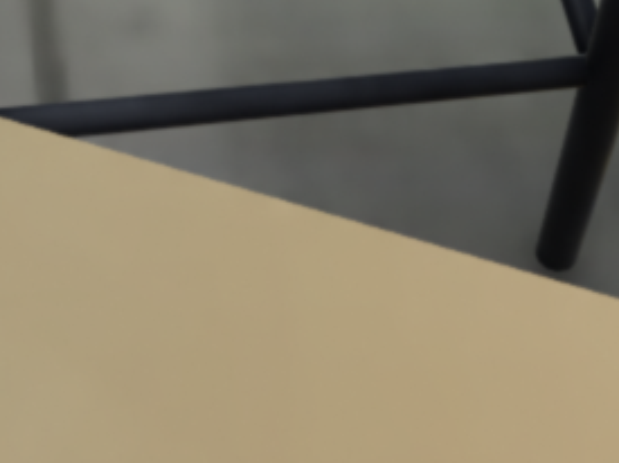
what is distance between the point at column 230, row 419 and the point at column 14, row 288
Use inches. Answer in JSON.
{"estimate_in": 1.2}

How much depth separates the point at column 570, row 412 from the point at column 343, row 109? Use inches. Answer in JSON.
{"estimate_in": 9.5}

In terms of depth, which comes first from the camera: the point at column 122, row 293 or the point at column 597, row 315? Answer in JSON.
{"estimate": "point at column 122, row 293"}

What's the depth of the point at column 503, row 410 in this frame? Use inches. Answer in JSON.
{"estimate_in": 6.9}

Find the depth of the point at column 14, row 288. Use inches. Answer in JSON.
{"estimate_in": 5.9}

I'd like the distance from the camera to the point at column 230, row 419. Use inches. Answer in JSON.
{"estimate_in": 6.1}

